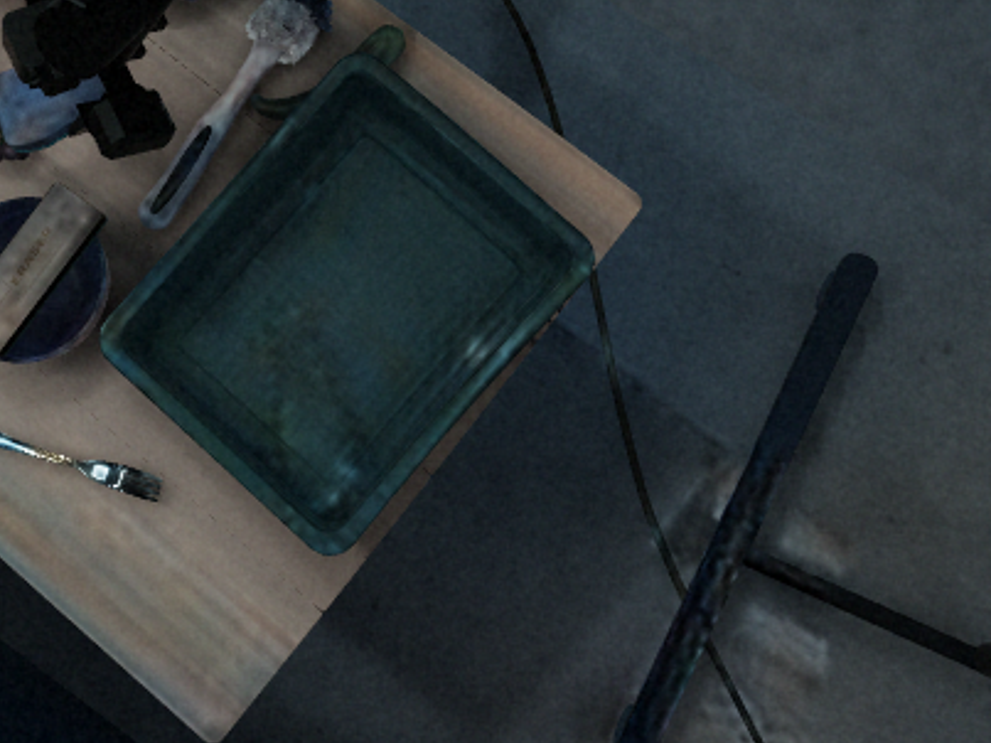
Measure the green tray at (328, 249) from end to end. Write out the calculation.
Physical size ≈ 34.4 cm
Edges: (210, 454), (481, 145)
Apparent size = √((481 - 210)² + (454 - 145)²) = 411 px
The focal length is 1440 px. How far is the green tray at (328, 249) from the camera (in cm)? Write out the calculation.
Distance from the camera = focal length · physical size / apparent size = 1440 · 34.4 / 411 = 120.5 cm
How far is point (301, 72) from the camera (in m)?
1.311
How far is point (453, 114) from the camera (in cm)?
128.9
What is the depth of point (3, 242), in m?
1.291
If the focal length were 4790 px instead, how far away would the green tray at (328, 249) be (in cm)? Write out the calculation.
Distance from the camera = focal length · physical size / apparent size = 4790 · 34.4 / 411 = 400.9 cm
